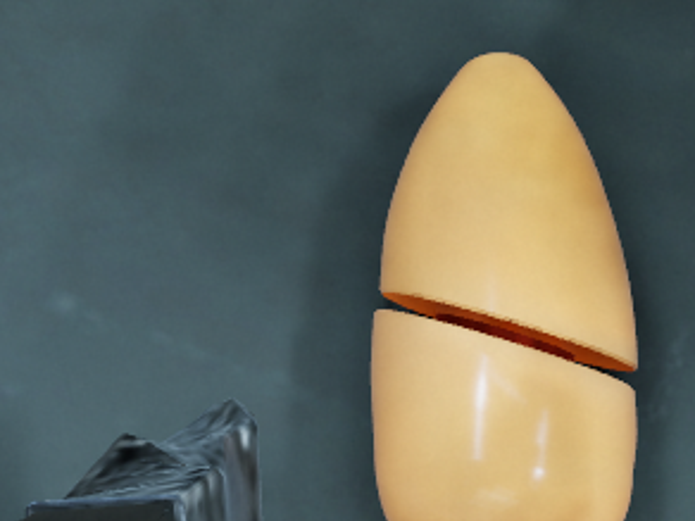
Measured from the camera, the orange carrot seen at (498, 415) is 17.7 cm away.
The photo places the spot at (346, 241) at a depth of 22.1 cm.
Measured from the camera, the closer of the spot at (520, 391) and the spot at (8, 151) is the spot at (520, 391).
